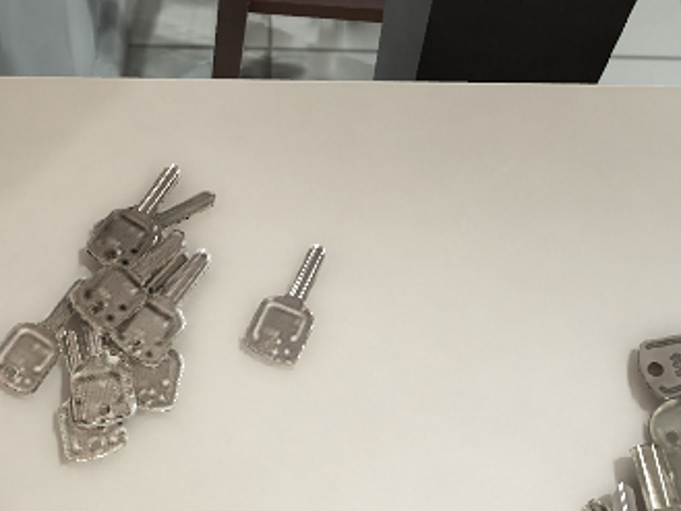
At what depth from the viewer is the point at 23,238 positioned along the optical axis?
0.404m

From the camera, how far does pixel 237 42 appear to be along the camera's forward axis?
136.3cm

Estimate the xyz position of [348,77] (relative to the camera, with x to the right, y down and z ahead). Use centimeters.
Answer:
(1.0, -23.1, 147.7)

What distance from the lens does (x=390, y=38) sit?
3.167 feet

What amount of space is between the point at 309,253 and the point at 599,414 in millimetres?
112

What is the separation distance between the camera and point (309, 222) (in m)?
0.414

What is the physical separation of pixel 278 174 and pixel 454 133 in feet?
0.226

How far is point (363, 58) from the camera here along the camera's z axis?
149.1 centimetres

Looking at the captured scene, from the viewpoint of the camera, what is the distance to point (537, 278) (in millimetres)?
410

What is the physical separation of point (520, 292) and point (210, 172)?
0.120 meters

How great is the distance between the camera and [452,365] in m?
0.394

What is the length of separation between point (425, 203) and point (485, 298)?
0.042 m

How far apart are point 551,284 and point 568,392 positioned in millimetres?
40

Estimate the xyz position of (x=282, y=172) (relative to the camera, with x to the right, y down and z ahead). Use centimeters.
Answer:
(-2.2, -3.1, 42.2)

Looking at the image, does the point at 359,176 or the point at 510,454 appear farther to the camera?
the point at 359,176

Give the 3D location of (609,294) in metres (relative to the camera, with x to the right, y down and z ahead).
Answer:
(0.094, 0.014, 0.409)

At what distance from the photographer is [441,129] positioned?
17.12 inches

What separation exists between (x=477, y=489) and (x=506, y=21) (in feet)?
1.590

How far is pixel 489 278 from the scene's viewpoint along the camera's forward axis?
1.342ft

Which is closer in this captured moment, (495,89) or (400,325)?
(400,325)

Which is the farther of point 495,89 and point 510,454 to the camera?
point 495,89
